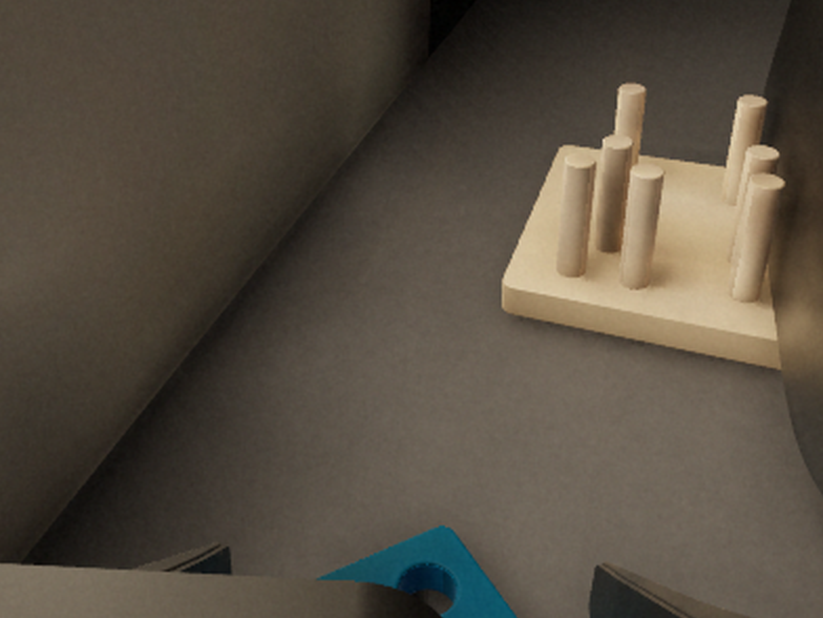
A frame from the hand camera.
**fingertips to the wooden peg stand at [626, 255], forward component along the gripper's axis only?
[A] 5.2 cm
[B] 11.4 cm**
[B]

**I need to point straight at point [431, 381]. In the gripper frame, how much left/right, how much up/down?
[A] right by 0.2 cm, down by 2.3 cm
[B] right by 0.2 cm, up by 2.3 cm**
[A]

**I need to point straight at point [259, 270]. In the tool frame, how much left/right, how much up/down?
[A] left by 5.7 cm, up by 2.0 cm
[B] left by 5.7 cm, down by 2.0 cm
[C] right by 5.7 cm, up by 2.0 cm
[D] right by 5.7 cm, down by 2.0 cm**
[B]

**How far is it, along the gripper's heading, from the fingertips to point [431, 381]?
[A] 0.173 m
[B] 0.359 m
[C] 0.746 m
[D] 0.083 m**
[D]

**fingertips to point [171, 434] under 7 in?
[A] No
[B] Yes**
[B]

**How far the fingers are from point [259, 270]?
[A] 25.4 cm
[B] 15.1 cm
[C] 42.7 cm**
[B]

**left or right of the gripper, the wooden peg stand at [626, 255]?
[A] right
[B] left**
[A]

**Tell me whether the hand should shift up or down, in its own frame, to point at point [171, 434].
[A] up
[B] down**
[B]

